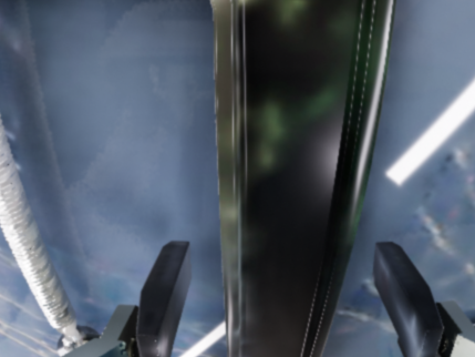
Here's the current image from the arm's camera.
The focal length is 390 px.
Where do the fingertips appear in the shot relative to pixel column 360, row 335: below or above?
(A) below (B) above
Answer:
(B)
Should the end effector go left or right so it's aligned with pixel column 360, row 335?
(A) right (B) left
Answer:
(A)
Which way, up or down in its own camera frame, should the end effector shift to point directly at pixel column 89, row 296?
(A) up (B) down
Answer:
(B)
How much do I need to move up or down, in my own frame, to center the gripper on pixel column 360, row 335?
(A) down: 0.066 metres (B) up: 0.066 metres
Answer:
(A)
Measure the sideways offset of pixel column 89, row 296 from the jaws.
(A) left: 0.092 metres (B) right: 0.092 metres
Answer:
(A)
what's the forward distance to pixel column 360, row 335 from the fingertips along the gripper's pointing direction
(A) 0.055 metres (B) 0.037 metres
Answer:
(B)
